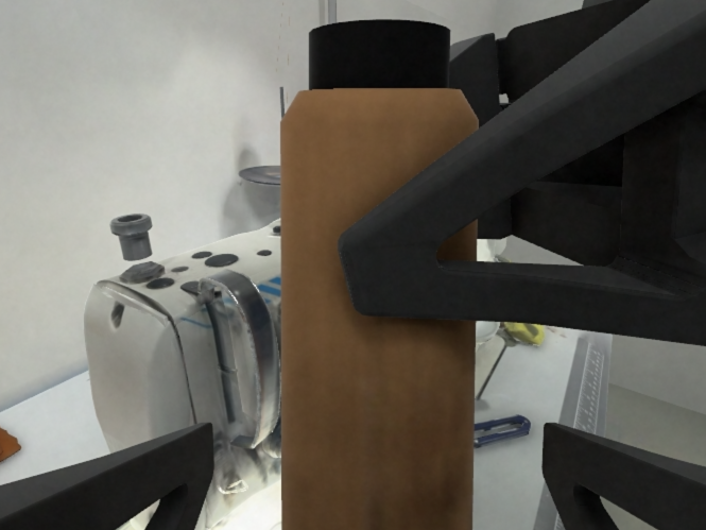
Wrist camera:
(1) How far forward until the jaws are level with the dark blue thread snips at pixel (505,421)?
Solution: Around 265 millimetres
(2) how far ahead of the gripper tips is the grey knob at pixel (135,229) along its axis
Solution: Around 85 millimetres
(3) How far ahead of the fingertips is the orange fabric at pixel (5,440), measured along the gripper's pointing direction?
Solution: Around 242 millimetres
(4) I'm trying to aim at the grey knob at pixel (135,229) — tell me the sideways and up/down shift.
Solution: 110 millimetres to the left / 49 millimetres up
(5) I want to know the distance between the gripper fingertips and the spot at pixel (252,239).
Solution: Around 176 millimetres
(6) How much do the fingers need to go left or right to get in line with the dark blue thread snips at pixel (505,421)?
Solution: 136 millimetres to the right
(7) For the orange fabric at pixel (5,440), what's the left/right correction for the gripper?
Solution: 333 millimetres to the left
